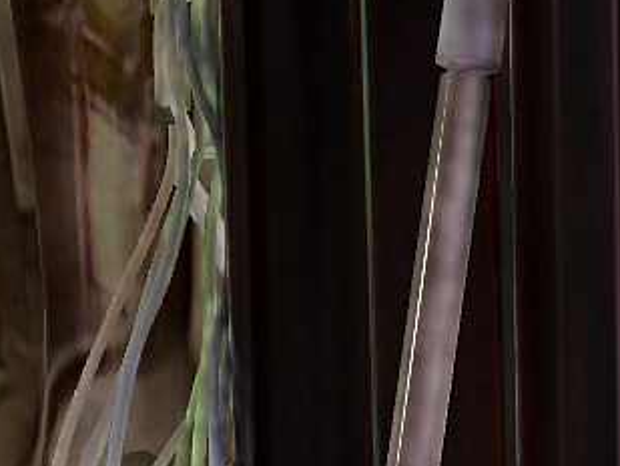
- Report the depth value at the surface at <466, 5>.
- The camera is 2.18 meters from the surface at <466, 5>.
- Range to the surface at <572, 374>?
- Close to 2.17 meters.
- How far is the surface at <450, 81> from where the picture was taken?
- Maybe 2.17 meters.
